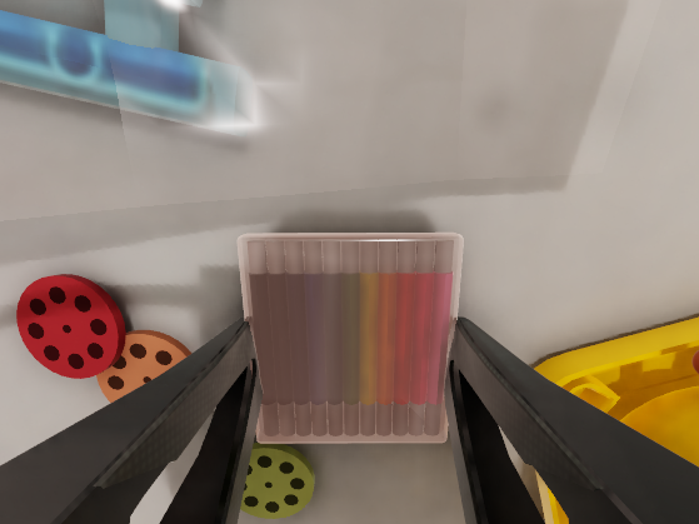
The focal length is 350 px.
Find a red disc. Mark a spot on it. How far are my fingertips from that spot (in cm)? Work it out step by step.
Where the fingertips would meet: pixel (351, 336), depth ≈ 10.2 cm
Red disc: pixel (56, 324), depth ≈ 10.0 cm
Ahead = object depth − fingertip depth = 10.0 − 10.2 = -0.2 cm
Right of the fingertips ≈ -8.3 cm
Down from the fingertips ≈ -0.3 cm
Total distance = √(ahead² + right² + down²) = √((-0.2)² + (-8.3)² + (-0.3)²) = 8.3 cm
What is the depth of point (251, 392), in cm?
9.3
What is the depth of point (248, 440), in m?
0.090
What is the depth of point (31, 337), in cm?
10.2
